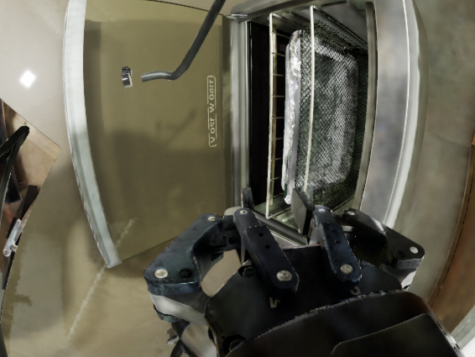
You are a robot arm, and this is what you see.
the frying basket at <311, 114> depth value	248 mm.
pixel <367, 1> depth value	159 mm.
pixel <243, 156> depth value	366 mm.
pixel <98, 286> depth value	298 mm.
wrist-cam vertical offset from the gripper axis to the frying basket at <311, 114>	62 mm up.
the frying basket at <311, 114> sideways correction	68 mm right.
TCP correction for pixel <367, 1>	123 mm right; 209 mm up.
L/R offset from the fingertips to pixel <243, 156>	9 mm left.
